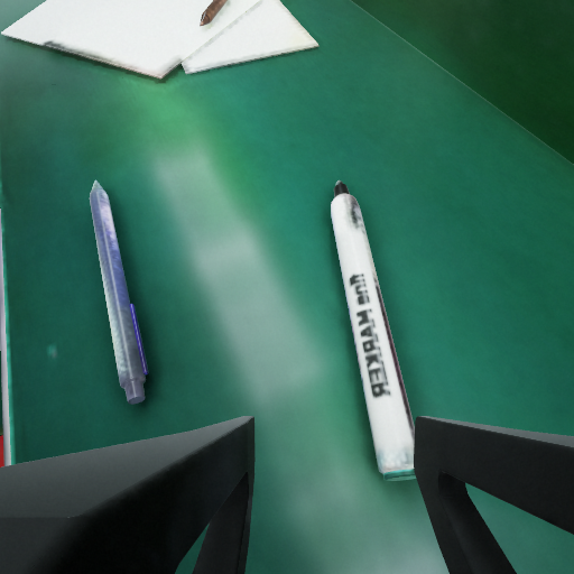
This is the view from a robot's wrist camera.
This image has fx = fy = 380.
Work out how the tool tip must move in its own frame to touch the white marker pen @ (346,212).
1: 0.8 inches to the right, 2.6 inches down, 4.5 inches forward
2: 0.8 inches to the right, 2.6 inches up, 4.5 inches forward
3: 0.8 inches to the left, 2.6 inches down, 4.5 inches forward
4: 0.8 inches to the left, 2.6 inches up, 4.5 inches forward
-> 2
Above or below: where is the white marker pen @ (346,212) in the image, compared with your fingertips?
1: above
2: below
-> 1
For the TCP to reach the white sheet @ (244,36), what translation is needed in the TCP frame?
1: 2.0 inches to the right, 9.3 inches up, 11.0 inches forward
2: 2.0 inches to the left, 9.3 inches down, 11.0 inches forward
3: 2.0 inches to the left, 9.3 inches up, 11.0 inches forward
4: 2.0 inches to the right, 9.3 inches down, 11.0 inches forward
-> 3
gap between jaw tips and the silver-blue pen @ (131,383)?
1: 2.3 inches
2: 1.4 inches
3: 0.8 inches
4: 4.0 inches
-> 4
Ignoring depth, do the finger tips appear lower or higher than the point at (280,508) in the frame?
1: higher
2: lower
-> 1
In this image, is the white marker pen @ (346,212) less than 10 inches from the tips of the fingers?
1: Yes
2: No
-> 1
